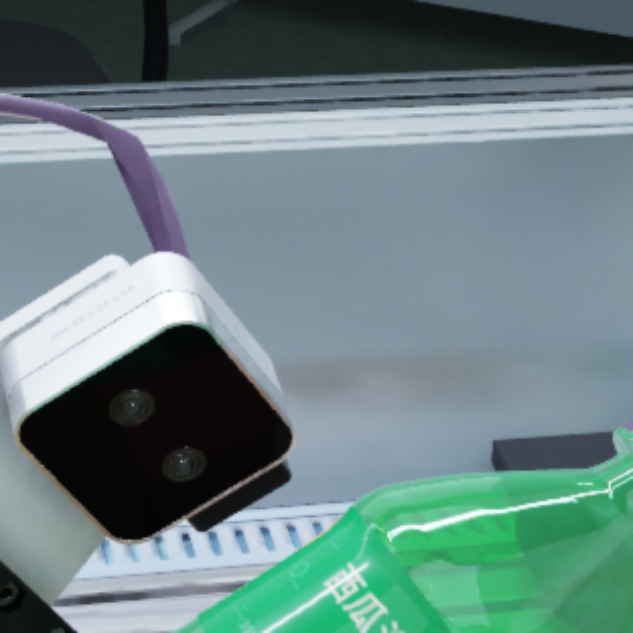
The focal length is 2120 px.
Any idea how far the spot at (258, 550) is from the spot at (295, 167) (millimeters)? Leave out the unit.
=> 409
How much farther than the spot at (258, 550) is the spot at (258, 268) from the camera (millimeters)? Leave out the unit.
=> 240
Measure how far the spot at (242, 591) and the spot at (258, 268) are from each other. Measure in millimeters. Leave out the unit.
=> 769
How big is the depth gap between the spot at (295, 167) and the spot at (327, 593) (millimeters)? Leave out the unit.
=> 906
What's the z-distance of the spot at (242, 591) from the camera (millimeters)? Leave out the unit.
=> 332
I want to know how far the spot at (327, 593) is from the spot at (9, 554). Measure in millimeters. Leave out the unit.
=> 118
